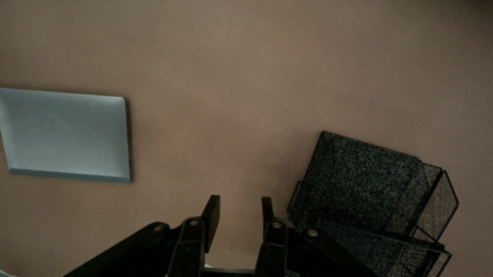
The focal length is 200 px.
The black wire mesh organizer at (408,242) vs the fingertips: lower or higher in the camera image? In the camera image, the black wire mesh organizer at (408,242) appears lower than the fingertips.
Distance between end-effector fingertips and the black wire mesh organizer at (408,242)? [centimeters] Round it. My estimate: 37 centimeters.
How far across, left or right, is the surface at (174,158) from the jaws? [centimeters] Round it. About 19 centimeters left, I think.
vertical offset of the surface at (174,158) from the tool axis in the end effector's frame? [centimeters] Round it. Shift 5 centimeters down.
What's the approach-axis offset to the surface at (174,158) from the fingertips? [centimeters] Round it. 33 centimeters in the pointing direction.
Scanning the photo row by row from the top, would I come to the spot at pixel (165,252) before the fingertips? Nope.
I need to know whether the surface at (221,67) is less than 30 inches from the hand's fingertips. Yep
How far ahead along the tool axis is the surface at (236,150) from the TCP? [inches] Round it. Still 13 inches.
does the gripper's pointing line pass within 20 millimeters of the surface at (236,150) Nope
